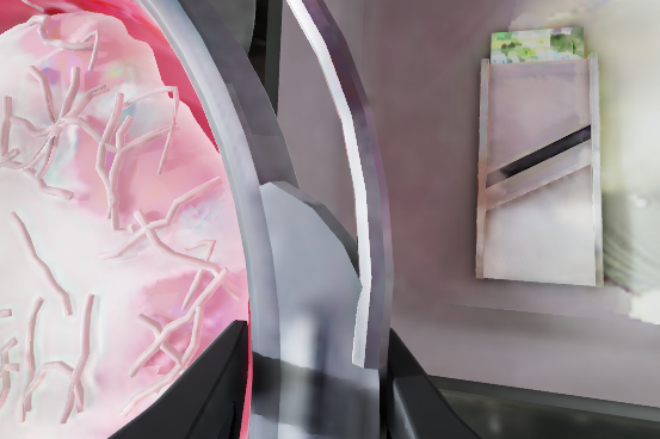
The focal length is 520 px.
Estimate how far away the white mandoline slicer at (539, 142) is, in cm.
39.9
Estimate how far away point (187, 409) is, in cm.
6.9
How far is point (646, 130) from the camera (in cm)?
38.4
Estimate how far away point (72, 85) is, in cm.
14.0
